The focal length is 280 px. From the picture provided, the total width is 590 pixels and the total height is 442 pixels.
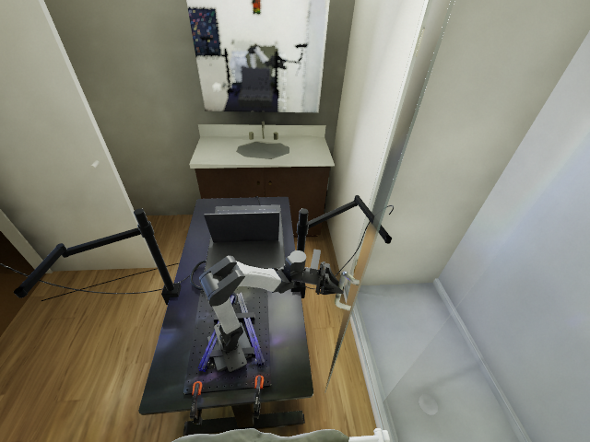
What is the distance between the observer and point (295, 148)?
2.219 m

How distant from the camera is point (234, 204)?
179.0 cm

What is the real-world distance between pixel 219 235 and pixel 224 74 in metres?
1.326

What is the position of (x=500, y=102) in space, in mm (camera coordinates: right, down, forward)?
(960, -555, 1312)

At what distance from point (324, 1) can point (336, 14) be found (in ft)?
0.360

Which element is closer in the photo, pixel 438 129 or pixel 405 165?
pixel 438 129

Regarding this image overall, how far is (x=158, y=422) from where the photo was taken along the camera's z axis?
60.49 inches

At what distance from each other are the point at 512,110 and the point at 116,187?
2.247 metres

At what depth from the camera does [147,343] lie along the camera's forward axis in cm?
185.9

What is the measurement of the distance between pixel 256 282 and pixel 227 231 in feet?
1.659

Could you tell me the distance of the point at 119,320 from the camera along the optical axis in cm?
196.6

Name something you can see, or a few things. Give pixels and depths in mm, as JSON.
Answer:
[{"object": "laptop", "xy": [242, 227], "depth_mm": 1319}]

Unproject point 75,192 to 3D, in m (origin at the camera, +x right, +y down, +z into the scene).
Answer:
(-1.406, -0.180, 1.792)

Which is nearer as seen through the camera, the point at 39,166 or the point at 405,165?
the point at 405,165

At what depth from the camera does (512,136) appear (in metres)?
1.437

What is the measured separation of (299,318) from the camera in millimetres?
1219

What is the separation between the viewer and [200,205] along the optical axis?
1.767 m

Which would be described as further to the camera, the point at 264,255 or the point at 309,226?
the point at 264,255
